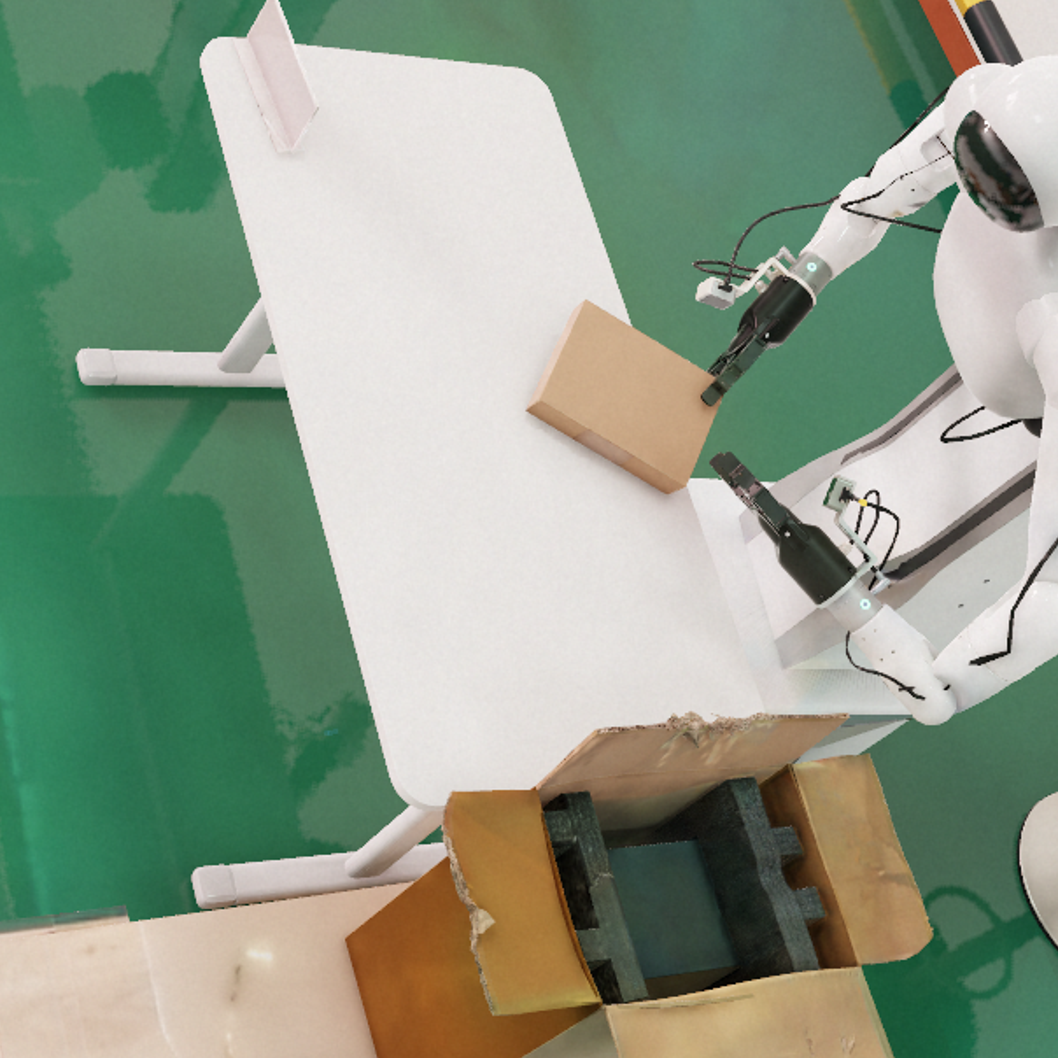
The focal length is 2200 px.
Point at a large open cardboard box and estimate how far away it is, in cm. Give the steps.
Position in the image: (470, 983)
Edges: (355, 976), (914, 877)
Apparent size = √((914 − 355)² + (976 − 877)²) = 568 px
Physical size ≈ 76.9 cm
Distance = focal length × physical size ÷ apparent size = 2200 × 76.9 ÷ 568 = 297.9 cm
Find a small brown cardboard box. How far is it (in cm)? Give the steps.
Position in the image: (652, 402)
Edges: (552, 352), (704, 443)
Apparent size = √((704 − 552)² + (443 − 352)²) = 177 px
Physical size ≈ 24.9 cm
Distance = focal length × physical size ÷ apparent size = 2200 × 24.9 ÷ 177 = 309.5 cm
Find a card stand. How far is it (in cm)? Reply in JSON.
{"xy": [279, 65], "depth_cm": 310.4}
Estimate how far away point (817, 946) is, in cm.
283.7
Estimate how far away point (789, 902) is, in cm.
279.3
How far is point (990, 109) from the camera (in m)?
2.507
